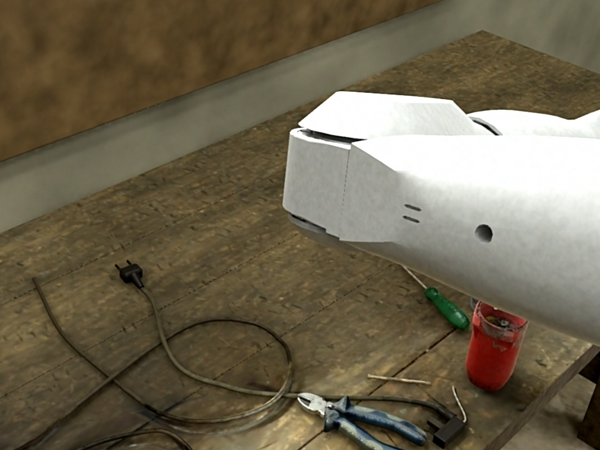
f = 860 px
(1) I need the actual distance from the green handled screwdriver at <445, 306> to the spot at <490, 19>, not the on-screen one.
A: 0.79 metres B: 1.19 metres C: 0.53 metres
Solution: B
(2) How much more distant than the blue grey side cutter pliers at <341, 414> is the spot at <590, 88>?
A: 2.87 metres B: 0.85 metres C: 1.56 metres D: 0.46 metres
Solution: B
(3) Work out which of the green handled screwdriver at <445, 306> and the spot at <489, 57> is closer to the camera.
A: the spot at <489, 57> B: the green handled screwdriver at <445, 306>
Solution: B
